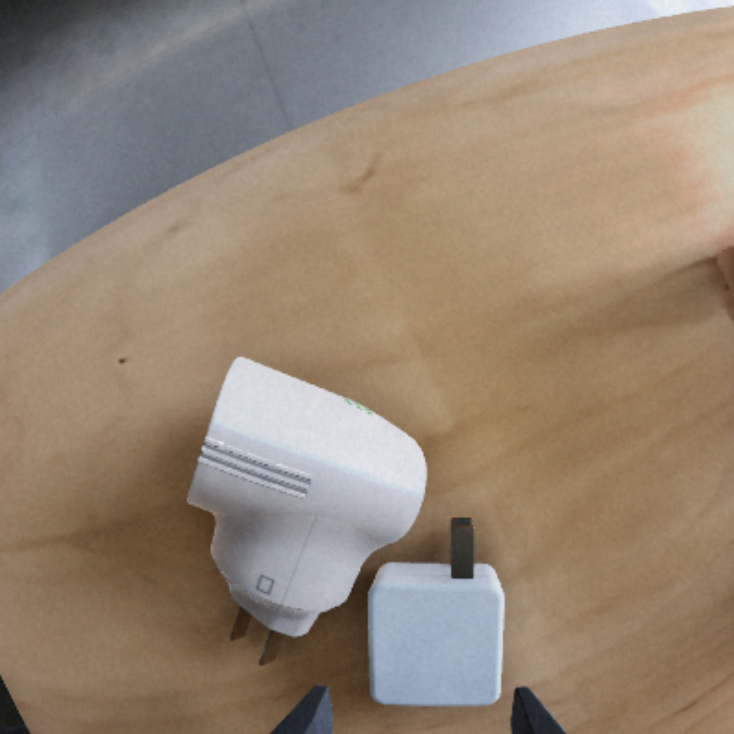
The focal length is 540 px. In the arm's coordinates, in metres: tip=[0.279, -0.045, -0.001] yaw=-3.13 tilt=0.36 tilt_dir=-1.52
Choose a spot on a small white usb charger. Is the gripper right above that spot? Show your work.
Small white usb charger: at (448, 631)
Where the gripper would land: (423, 676)
Gap right in the image ≈ 0.006 m
Gap up in the image ≈ 0.014 m
Image right, in the arm's axes = (cos(yaw), sin(yaw)) = (cos(-3.13), sin(-3.13)) = (-1.000, -0.012)
Image up, in the arm's axes = (-sin(yaw), cos(yaw)) = (0.012, -1.000)
Move = gap right × image right + gap up × image up = 0.006 × (-1.000, -0.012) + 0.014 × (0.012, -1.000) = (-0.006, -0.014) m
New position = tip + move = (0.279, -0.045) + (-0.006, -0.014) = (0.273, -0.059) m
Distance to move = √((-0.006)² + (-0.014)²) = 0.015 m
Lined up (within 0.02 m)? 0.015 < 0.02, so yes
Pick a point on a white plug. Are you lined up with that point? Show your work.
White plug: at (283, 526)
Where the gripper would land: (423, 676)
Gap right in the image ≈ -0.031 m
Gap up in the image ≈ 0.045 m
Image right, in the arm's axes = (cos(yaw), sin(yaw)) = (cos(-3.13), sin(-3.13)) = (-1.000, -0.012)
Image up, in the arm's axes = (-sin(yaw), cos(yaw)) = (0.012, -1.000)
Move = gap right × image right + gap up × image up = -0.031 × (-1.000, -0.012) + 0.045 × (0.012, -1.000) = (0.032, -0.045) m
New position = tip + move = (0.279, -0.045) + (0.032, -0.045) = (0.311, -0.090) m
Distance to move = √(0.032² + (-0.045)²) = 0.055 m
Lined up (within 0.02 m)? 0.055 ≥ 0.02, so no
